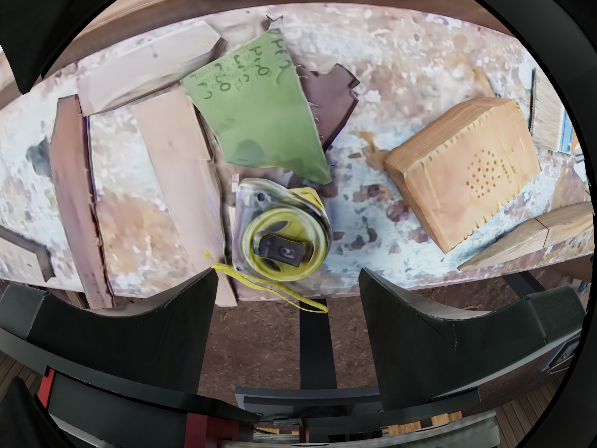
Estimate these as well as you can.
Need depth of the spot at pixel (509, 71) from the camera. 14.1 cm from the camera.
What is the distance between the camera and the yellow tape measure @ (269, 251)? Depth: 16.9 cm.
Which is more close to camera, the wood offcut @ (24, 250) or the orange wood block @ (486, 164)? The orange wood block, by the look of it.
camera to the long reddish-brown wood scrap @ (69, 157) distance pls The depth is 16.2 cm.
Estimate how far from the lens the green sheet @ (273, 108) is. 15.7 cm.
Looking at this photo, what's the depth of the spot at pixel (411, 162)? It's about 14.1 cm away.
